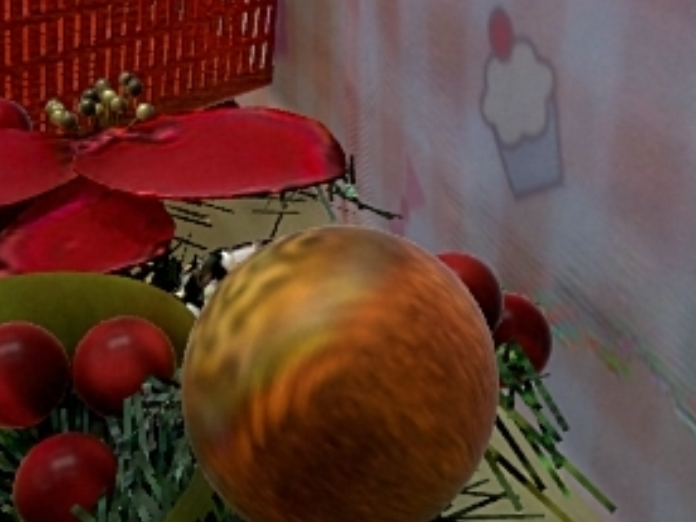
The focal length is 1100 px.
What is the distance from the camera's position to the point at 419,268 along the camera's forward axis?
0.418 feet

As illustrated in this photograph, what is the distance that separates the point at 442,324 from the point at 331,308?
1.3cm

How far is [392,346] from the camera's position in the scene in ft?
0.392

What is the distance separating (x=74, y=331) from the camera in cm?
19.4

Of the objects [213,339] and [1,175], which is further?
[1,175]

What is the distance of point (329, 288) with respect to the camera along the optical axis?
0.122 m

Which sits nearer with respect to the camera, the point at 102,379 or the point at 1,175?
the point at 102,379

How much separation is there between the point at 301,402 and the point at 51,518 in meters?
0.066

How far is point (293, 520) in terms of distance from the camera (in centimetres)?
12.4

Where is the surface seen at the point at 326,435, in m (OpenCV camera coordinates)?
(-0.002, 0.018, 0.118)

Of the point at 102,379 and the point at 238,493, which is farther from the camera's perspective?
the point at 102,379

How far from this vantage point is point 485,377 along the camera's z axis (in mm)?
127

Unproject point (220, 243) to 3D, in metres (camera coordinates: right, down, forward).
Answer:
(-0.043, -0.006, 0.372)

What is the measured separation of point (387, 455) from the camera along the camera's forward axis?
11.9 centimetres

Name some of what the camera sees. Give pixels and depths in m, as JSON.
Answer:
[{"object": "gold ball ornament", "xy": [336, 412], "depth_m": 0.118}]

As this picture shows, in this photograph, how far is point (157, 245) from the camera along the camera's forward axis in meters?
0.211
